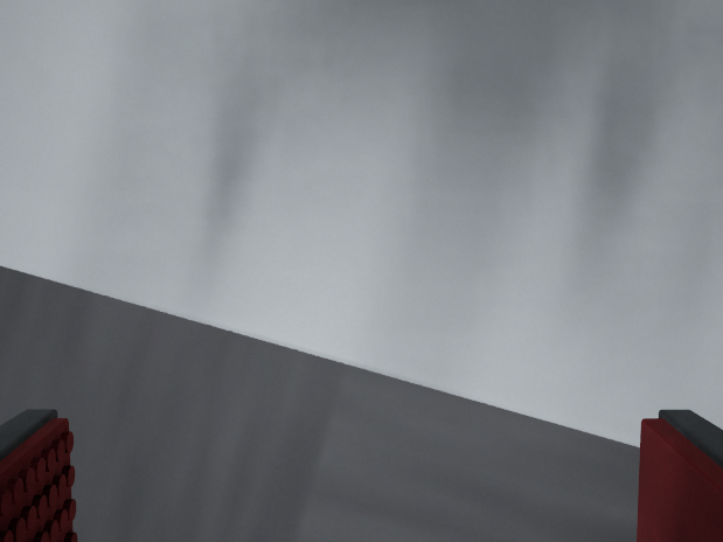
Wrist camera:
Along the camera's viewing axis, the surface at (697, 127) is 22.2 cm out.
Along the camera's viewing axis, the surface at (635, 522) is 99.2 cm out.
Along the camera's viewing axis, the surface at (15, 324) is 96.9 cm out.
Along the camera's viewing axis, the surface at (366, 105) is 22.2 cm out.
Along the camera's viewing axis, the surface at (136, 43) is 22.1 cm out.
